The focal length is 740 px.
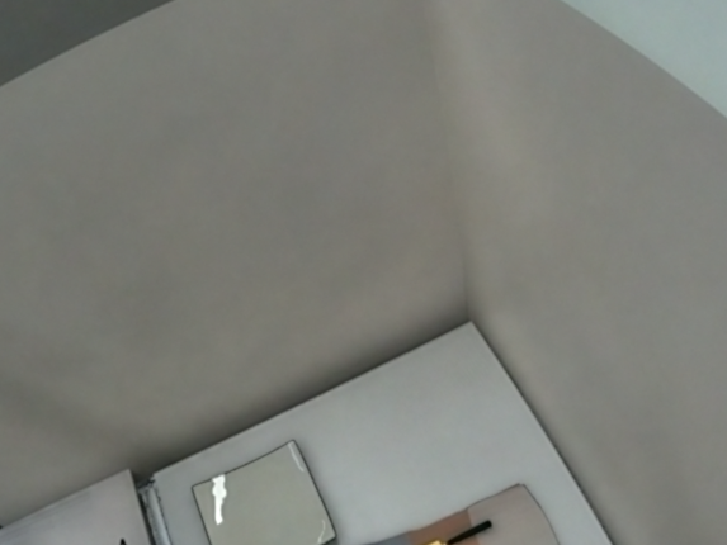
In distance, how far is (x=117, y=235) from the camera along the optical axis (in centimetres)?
99.1

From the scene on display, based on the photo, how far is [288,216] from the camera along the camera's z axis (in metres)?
1.11

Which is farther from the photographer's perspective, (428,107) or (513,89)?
(428,107)

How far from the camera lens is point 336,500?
126.3 centimetres

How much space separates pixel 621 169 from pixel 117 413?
93.9 cm

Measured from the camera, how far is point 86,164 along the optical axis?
89.6 cm

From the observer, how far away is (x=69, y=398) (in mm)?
1155

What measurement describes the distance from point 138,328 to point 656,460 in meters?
0.80

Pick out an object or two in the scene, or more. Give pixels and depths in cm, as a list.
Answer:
- white square plate (269, 527): 123.7 cm

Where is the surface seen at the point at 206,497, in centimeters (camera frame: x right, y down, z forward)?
(-28.4, 41.4, 128.3)

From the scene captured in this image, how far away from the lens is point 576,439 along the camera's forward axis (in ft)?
3.81

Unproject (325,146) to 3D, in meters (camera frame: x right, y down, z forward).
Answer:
(-0.051, -0.182, 1.055)

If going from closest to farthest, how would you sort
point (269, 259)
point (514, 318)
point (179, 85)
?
1. point (179, 85)
2. point (269, 259)
3. point (514, 318)

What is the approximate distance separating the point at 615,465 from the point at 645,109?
23.60 inches

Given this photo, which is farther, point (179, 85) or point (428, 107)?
point (428, 107)

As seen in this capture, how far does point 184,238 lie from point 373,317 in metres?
0.44

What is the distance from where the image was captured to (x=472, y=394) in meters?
1.36

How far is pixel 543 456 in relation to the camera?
4.135 ft
